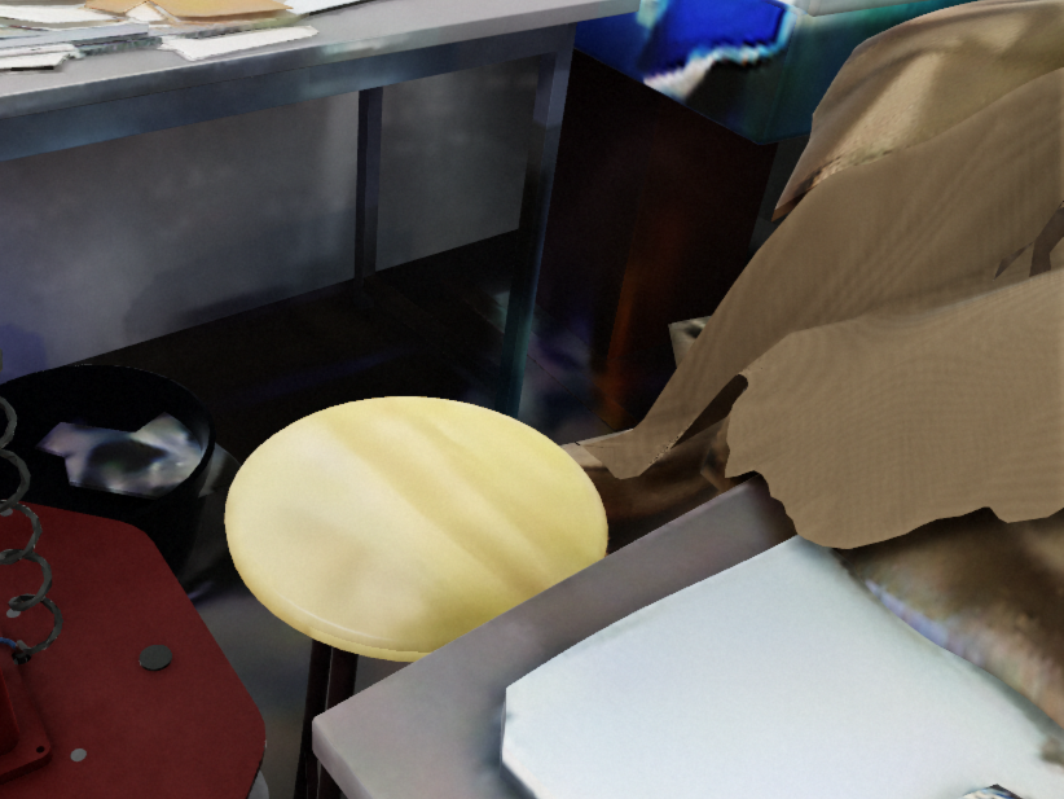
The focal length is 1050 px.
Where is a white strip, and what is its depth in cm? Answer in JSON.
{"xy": [221, 45], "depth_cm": 109.1}
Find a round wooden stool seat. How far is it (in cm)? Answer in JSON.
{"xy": [343, 528], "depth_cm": 73.4}
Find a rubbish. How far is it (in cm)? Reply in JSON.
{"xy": [115, 464], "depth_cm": 135.6}
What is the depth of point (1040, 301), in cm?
43.5
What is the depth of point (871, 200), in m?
0.626
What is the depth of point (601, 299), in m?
1.893
